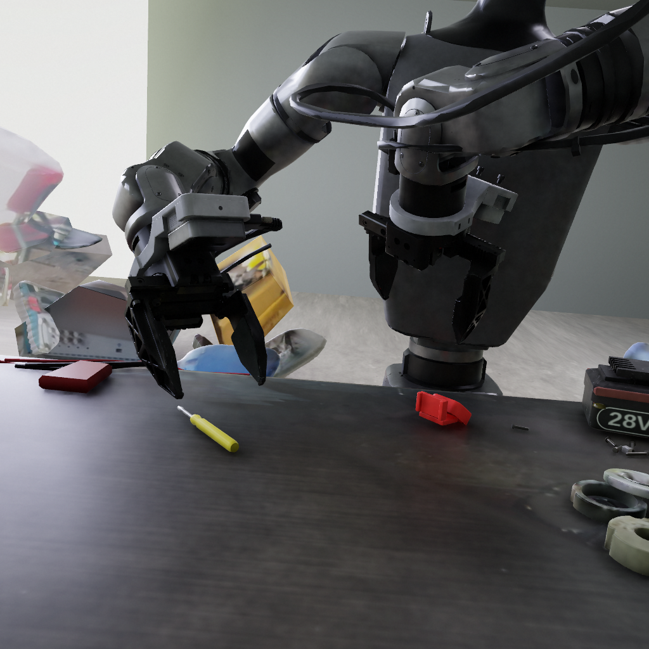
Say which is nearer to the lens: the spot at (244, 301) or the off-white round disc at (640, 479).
off-white round disc at (640, 479)
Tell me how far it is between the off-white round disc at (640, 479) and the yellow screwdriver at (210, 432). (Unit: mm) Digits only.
289
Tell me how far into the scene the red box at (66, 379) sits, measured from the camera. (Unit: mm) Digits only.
505
